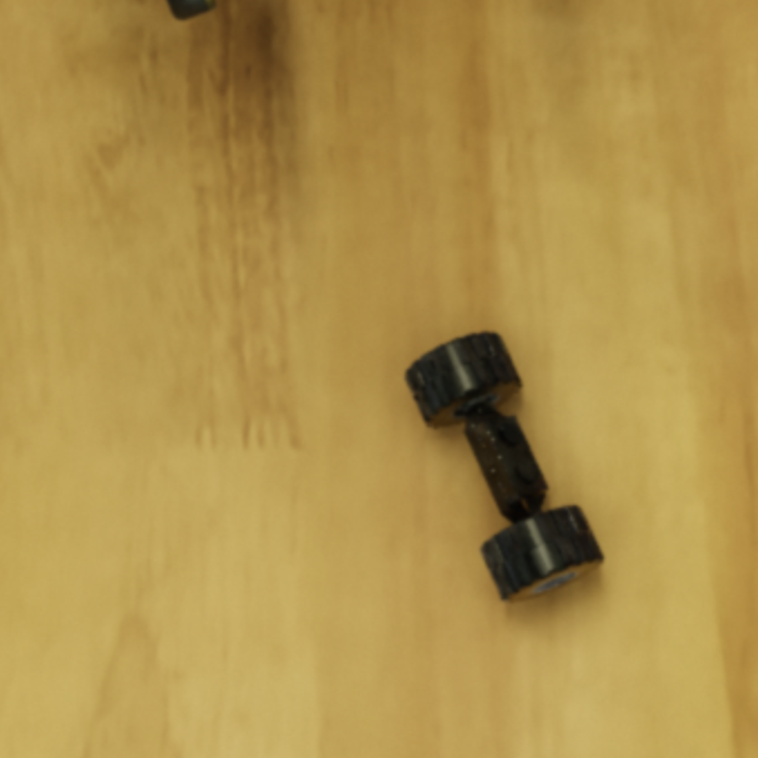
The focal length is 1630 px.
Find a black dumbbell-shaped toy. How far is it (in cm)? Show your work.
Location: (537, 560)
Endpoints: (443, 344), (557, 587)
Size in the image = sqrt((557 - 443)^2 + (587 - 344)^2) = 268 px
True size ≈ 5.1 cm
Depth = focal length * true size / size in the image = 1630 * 5.1 / 268 = 31.0 cm
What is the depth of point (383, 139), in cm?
35.4
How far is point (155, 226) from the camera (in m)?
0.355
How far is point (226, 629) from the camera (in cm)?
32.2
